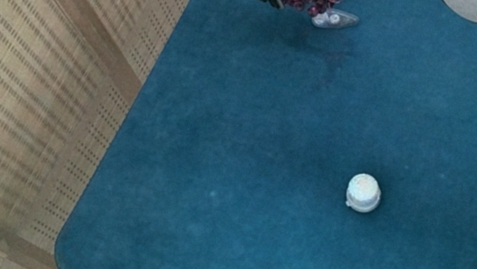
Prompt: Could a parallel gripper set to 0.02 meters close around the white tapered cylinder at pixel (361, 189)?
Response: No

Prompt: If I'm looking through this camera, how far away is the white tapered cylinder at pixel (361, 189)?
Response: Around 1.21 meters

